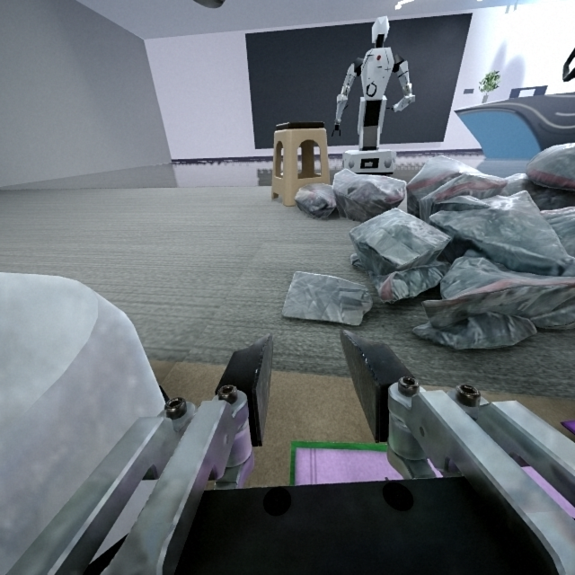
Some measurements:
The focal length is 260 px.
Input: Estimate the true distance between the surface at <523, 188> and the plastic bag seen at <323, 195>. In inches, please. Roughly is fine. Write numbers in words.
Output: Thirty-one inches.
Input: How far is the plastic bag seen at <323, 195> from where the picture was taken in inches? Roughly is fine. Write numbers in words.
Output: Fifty-three inches.
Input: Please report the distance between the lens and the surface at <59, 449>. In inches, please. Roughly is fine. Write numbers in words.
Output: Five inches.
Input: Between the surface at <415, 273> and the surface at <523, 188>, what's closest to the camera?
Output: The surface at <415, 273>.
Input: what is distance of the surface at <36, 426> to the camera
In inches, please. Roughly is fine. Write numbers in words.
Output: Five inches.
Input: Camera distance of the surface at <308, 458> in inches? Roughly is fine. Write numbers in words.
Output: Ten inches.
